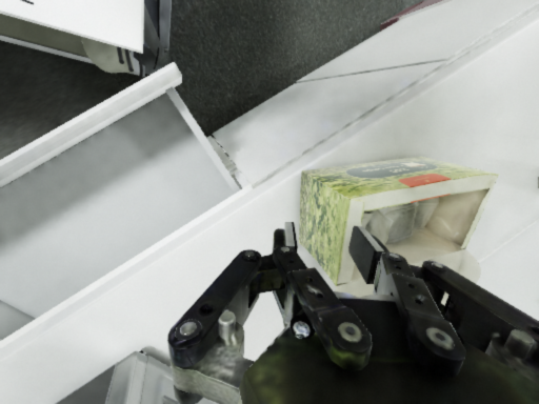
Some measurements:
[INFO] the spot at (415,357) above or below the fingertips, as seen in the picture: below
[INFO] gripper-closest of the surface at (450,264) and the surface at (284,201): the surface at (284,201)
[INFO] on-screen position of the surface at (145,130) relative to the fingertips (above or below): above
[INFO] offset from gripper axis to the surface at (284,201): left by 0.7 in; down by 1.6 in
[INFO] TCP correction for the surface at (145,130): left by 11.1 in; up by 2.6 in
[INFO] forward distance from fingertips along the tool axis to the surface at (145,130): 11.7 in
